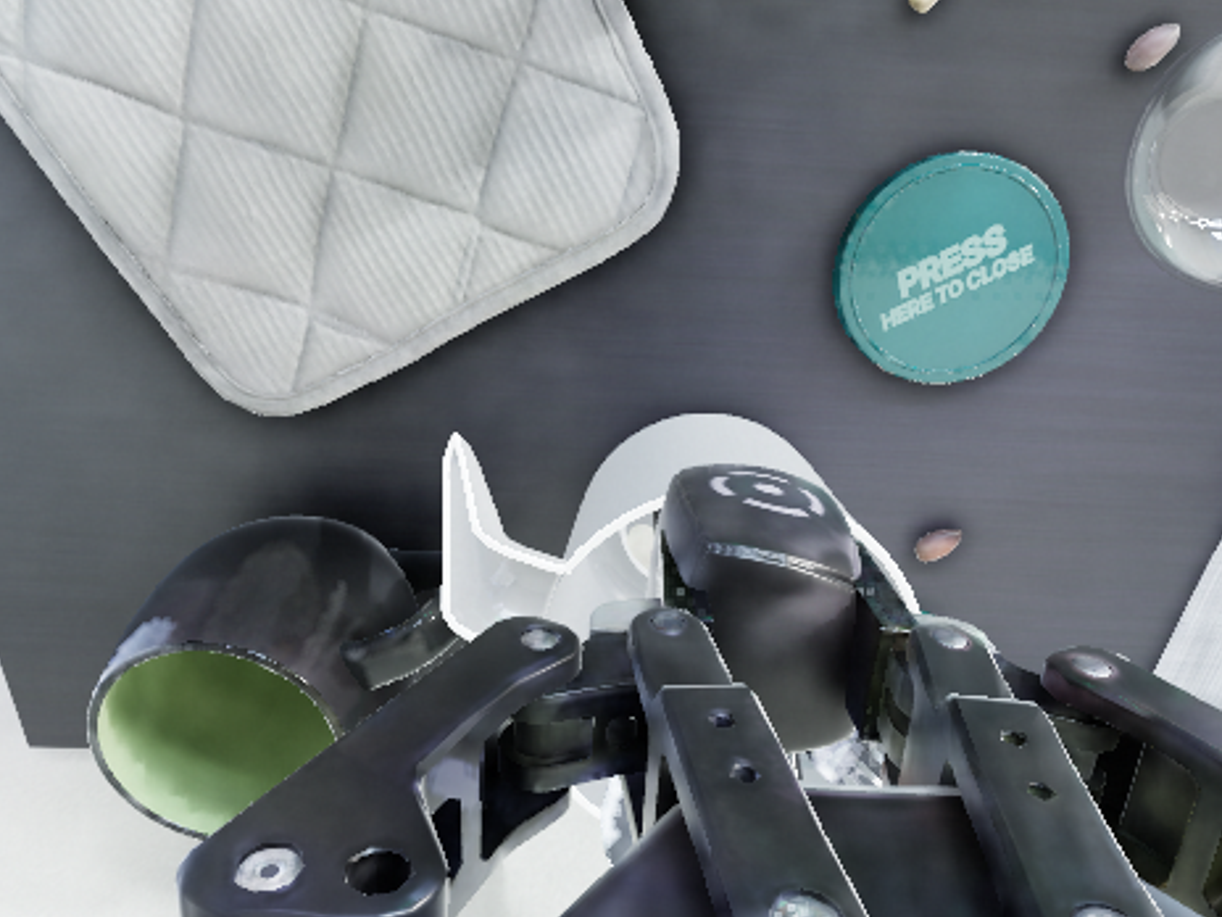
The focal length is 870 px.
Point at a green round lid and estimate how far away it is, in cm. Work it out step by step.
Position in the image: (925, 256)
Opposite edges: (834, 267), (1069, 267)
Span in pixels = 1069 − 834 = 235 px
Physical span ≈ 9.0 cm
Depth = focal length × physical span / span in pixels = 870 × 9.0 / 235 = 33.3 cm
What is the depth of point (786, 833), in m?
0.080
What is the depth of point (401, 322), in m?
0.330
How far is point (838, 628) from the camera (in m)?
0.146
